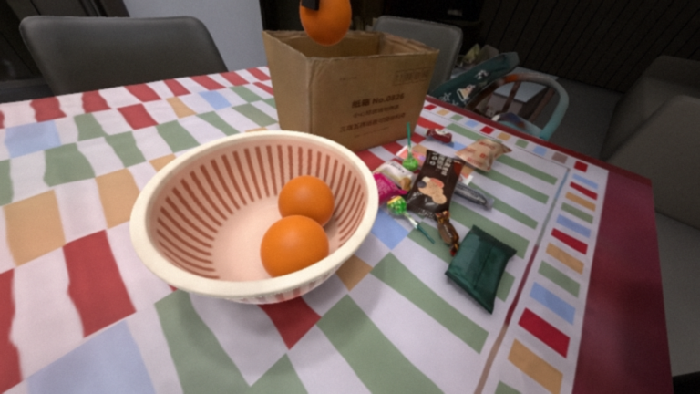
<question>For the tan cookie packet located at (x=488, y=153) and the orange located at (x=317, y=27), how much farther from the camera is the first?
A) 7.2 centimeters
B) 12.0 centimeters</question>
<answer>B</answer>
<question>Which of point (x=194, y=196) and the green lollipop located at (x=397, y=202) is at the front, depth-wise?
A) point (x=194, y=196)
B) the green lollipop located at (x=397, y=202)</question>
<answer>A</answer>
<question>Camera distance of the silver stick packet located at (x=478, y=194)?
A) 93.7 centimeters
B) 158.8 centimeters
C) 55.4 centimeters
D) 32.7 centimeters</question>
<answer>D</answer>
<question>Checking: how far is the dark brown cracker packet located at (x=431, y=186) from my camera right now?
A) 60.8 centimeters
B) 16.8 centimeters
C) 32.0 centimeters
D) 115.7 centimeters</question>
<answer>C</answer>
<question>What's the depth to the dark green snack packet located at (x=479, y=248)?
A) 13.1 centimeters
B) 6.6 centimeters
C) 26.2 centimeters</question>
<answer>C</answer>
<question>Looking at this photo, what's the depth of point (x=286, y=285)?
A) 13.8 centimeters
B) 8.3 centimeters</question>
<answer>A</answer>
<question>At what distance from the camera does point (x=421, y=202) appear?
A) 145.9 centimeters
B) 14.2 centimeters
C) 30.8 centimeters
D) 67.0 centimeters</question>
<answer>C</answer>
